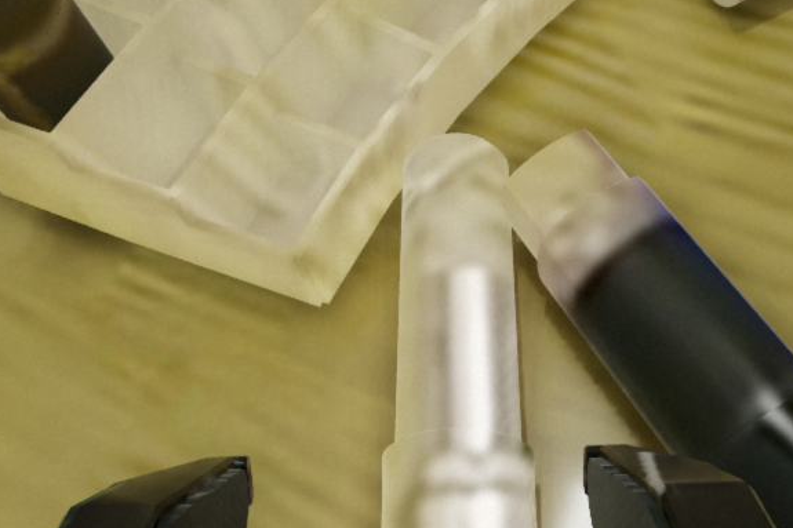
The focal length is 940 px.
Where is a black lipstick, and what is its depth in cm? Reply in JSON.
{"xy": [717, 388], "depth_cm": 11.8}
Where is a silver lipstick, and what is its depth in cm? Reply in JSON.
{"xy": [470, 381], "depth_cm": 12.6}
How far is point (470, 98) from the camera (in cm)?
16.8
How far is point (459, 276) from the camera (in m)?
0.134
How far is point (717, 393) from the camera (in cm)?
11.8
